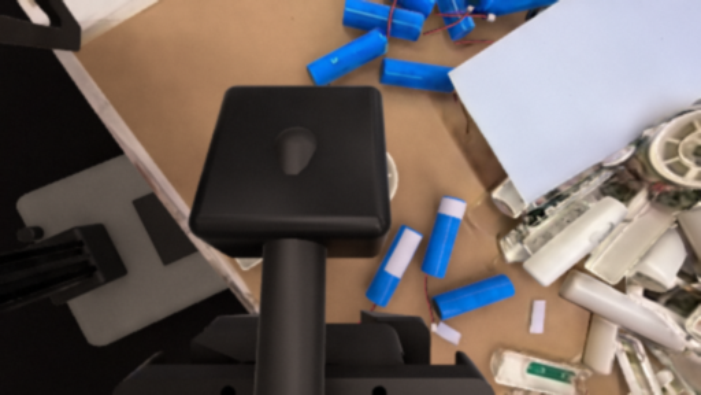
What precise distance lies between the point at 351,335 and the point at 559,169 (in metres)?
0.227

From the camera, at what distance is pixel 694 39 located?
0.677ft

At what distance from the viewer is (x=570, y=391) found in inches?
10.87

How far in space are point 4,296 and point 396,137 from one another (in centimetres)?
71.4

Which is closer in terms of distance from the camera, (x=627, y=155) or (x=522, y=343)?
(x=627, y=155)

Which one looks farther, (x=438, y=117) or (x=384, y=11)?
(x=438, y=117)

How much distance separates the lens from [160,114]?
23.8 cm

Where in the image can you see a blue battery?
(436, 250)

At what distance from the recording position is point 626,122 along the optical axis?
216 millimetres

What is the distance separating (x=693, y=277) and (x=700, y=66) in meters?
0.171

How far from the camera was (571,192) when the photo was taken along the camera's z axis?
0.785 ft

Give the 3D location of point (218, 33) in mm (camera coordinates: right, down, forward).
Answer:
(-118, -147, 241)

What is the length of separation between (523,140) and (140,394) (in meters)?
0.268

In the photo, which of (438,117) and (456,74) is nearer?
(456,74)

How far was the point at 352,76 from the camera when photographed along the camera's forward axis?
25.5cm

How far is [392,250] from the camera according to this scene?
24.4cm

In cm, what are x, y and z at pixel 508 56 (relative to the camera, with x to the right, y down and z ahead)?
(12.6, -11.2, 21.4)

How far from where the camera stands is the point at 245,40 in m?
0.244
